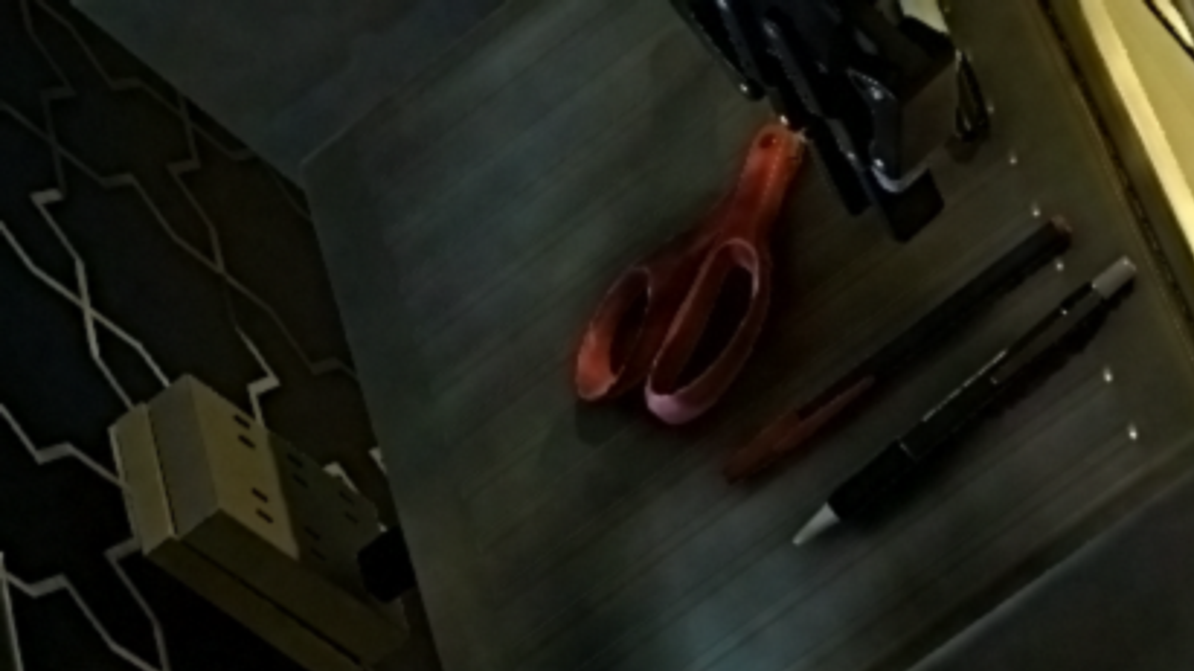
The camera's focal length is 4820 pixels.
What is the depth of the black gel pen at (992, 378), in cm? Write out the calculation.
Actual size ≈ 14.6 cm
Opposite edges: (794, 542), (1131, 264)
Size in pixels = sqrt((1131 - 794)^2 + (542 - 264)^2) = 437 px
Depth = focal length * actual size / size in pixels = 4820 * 14.6 / 437 = 161.0 cm
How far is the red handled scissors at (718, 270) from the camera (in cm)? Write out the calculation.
Actual size ≈ 10.0 cm
Opposite edges: (632, 386), (801, 161)
Size in pixels = sqrt((801 - 632)^2 + (386 - 161)^2) = 281 px
Depth = focal length * actual size / size in pixels = 4820 * 10.0 / 281 = 171.5 cm
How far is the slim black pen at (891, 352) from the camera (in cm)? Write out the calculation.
Actual size ≈ 14.6 cm
Opposite edges: (725, 479), (1063, 221)
Size in pixels = sqrt((1063 - 725)^2 + (479 - 221)^2) = 425 px
Depth = focal length * actual size / size in pixels = 4820 * 14.6 / 425 = 165.6 cm
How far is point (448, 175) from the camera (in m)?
1.81
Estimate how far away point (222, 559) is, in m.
1.89
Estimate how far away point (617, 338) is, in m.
1.72
